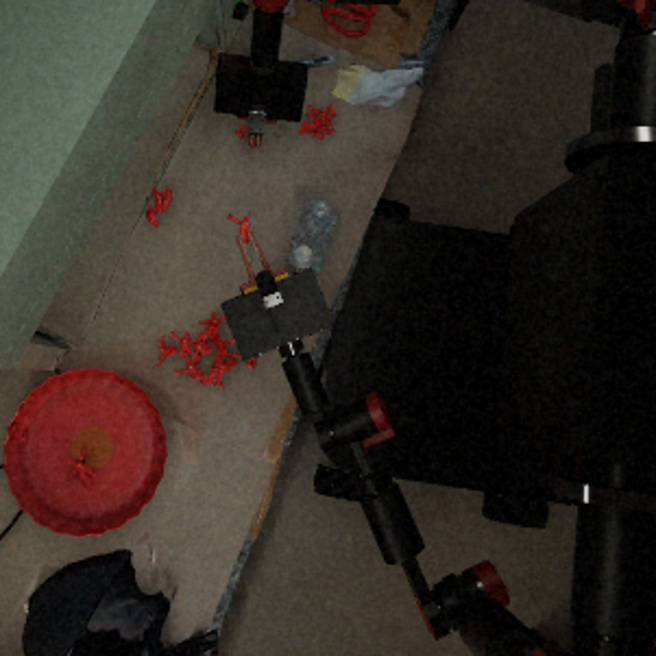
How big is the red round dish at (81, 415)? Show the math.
True size ≈ 25.3 cm
Opposite edges: (25, 511), (144, 392)
Size in pixels = √((144 - 25)² + (511 - 392)²) = 168 px
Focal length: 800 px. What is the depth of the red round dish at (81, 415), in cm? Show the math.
Depth = focal length · true size / size in pixels = 800 · 25.3 / 168 = 120.5 cm
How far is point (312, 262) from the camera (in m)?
1.319
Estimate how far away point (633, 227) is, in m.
0.767
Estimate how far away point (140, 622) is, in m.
1.198
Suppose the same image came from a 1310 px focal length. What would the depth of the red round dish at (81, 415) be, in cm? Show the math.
Depth = focal length · true size / size in pixels = 1310 · 25.3 / 168 = 197.3 cm
